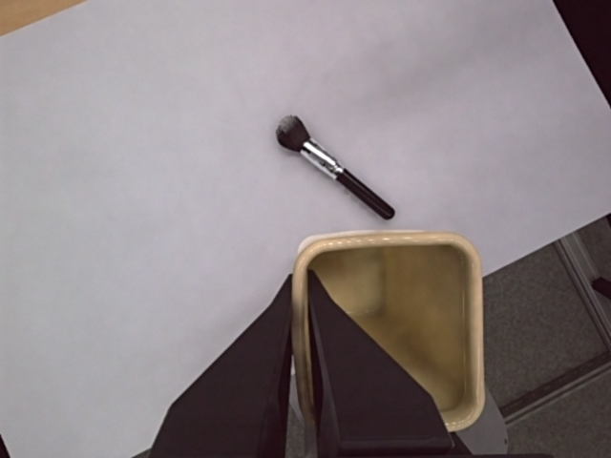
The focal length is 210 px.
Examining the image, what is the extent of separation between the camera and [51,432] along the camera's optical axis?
0.739ft

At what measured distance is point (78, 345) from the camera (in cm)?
22.9

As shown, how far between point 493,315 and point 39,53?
139.3 centimetres

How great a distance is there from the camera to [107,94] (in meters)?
0.239

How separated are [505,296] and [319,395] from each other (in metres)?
1.185

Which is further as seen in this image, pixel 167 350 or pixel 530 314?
pixel 530 314

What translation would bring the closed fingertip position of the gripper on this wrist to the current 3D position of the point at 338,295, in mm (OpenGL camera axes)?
(32, -32, -72)

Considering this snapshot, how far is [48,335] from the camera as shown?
22.9 cm

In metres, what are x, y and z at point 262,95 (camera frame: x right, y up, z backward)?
(-0.052, 0.158, -0.245)

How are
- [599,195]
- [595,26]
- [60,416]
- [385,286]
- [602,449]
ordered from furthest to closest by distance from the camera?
[602,449] > [595,26] > [599,195] > [60,416] > [385,286]

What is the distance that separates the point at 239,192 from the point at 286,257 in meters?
0.094

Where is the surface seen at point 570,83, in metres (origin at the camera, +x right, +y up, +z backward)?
(0.330, 0.182, -0.257)

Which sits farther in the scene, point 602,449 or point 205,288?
point 602,449

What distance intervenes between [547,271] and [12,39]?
5.170 feet

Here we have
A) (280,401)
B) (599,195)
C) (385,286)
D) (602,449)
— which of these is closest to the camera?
(280,401)

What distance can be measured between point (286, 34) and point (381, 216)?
0.245 meters

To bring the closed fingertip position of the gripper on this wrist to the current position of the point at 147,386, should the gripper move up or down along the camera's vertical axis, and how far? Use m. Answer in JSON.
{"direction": "down", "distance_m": 0.148}

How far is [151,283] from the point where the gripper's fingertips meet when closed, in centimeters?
21.3

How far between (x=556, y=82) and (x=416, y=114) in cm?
18.2

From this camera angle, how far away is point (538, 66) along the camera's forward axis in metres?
0.257

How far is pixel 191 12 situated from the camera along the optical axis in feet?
0.805

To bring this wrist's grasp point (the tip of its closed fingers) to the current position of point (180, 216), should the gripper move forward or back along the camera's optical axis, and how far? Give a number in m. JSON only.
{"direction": "forward", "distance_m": 0.123}

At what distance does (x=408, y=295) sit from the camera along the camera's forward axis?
0.468ft

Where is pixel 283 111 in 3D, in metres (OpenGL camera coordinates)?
(-0.027, 0.140, -0.245)

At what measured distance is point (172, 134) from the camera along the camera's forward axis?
0.240m

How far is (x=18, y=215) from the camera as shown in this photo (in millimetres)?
232

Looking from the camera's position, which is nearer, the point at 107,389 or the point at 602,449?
the point at 107,389
